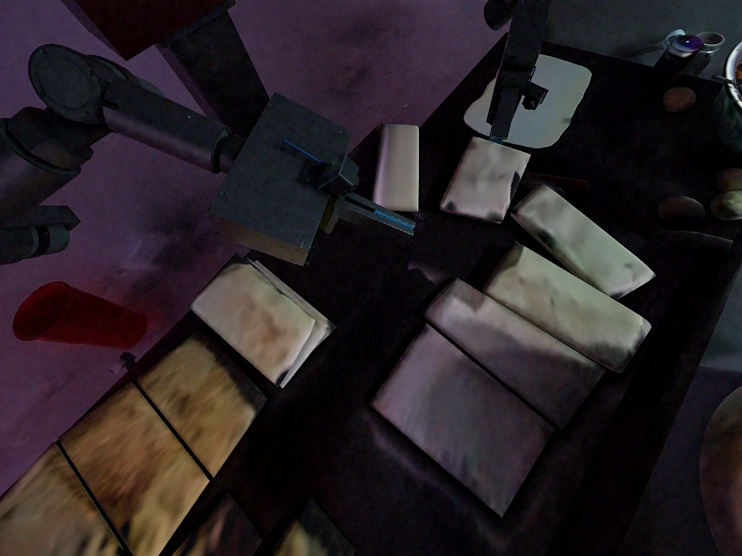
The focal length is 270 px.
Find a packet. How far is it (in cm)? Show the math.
Pixel: (252, 300)
Endpoints: (232, 346), (281, 291)
Apparent size = sqrt((281 - 232)^2 + (346 - 291)^2) = 74 px
True size: about 8.9 cm
Distance = focal length * true size / apparent size = 270 * 8.9 / 74 = 32.5 cm
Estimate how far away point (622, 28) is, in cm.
87.8
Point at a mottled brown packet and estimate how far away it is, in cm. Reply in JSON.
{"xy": [196, 377], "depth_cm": 35.8}
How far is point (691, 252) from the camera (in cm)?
42.4
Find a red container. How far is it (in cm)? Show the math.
Pixel: (46, 312)
Endpoints: (78, 344), (82, 290)
Apparent size = sqrt((82 - 78)^2 + (344 - 290)^2) = 54 px
True size: about 26.9 cm
Distance = focal length * true size / apparent size = 270 * 26.9 / 54 = 134.5 cm
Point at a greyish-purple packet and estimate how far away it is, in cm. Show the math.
Pixel: (487, 455)
Endpoints: (431, 458), (496, 380)
Apparent size = sqrt((496 - 431)^2 + (458 - 380)^2) = 102 px
True size: about 10.9 cm
Distance = focal length * true size / apparent size = 270 * 10.9 / 102 = 28.9 cm
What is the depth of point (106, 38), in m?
0.370
